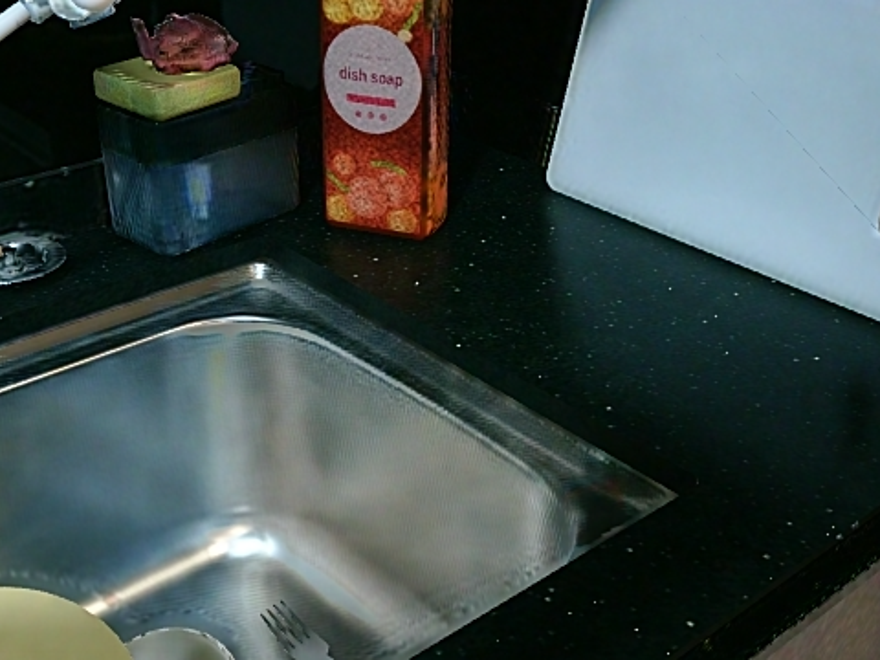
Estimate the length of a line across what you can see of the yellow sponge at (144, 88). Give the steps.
Physical size: about 10.1 cm
Endpoints: (93, 84), (236, 96)
Size in pixels = sqrt((236 - 93)^2 + (96 - 84)^2) = 144 px
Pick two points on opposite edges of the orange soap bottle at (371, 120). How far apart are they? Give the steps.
Physical size: about 9.5 cm
Endpoints: (323, 120), (448, 120)
Size in pixels = 448 - 323 = 125 px
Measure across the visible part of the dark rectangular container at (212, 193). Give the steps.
Physical size: about 14.9 cm
Endpoints: (110, 204), (298, 184)
Size in pixels = sqrt((298 - 110)^2 + (204 - 184)^2) = 189 px
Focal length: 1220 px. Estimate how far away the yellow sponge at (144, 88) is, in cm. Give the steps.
Distance = focal length * physical size / size in pixels = 1220 * 10.1 / 144 = 85.6 cm
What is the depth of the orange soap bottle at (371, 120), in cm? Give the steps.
Distance = focal length * physical size / size in pixels = 1220 * 9.5 / 125 = 92.7 cm
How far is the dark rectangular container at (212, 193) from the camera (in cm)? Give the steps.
Distance = focal length * physical size / size in pixels = 1220 * 14.9 / 189 = 96.2 cm
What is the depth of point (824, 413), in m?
0.74
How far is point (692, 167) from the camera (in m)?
0.94
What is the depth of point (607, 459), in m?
0.73
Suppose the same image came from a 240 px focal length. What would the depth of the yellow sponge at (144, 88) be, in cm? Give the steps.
Distance = focal length * physical size / size in pixels = 240 * 10.1 / 144 = 16.8 cm
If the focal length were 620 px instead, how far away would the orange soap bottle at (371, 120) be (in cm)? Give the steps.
Distance = focal length * physical size / size in pixels = 620 * 9.5 / 125 = 47.1 cm
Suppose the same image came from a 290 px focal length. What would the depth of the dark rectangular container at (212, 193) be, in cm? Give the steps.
Distance = focal length * physical size / size in pixels = 290 * 14.9 / 189 = 22.9 cm
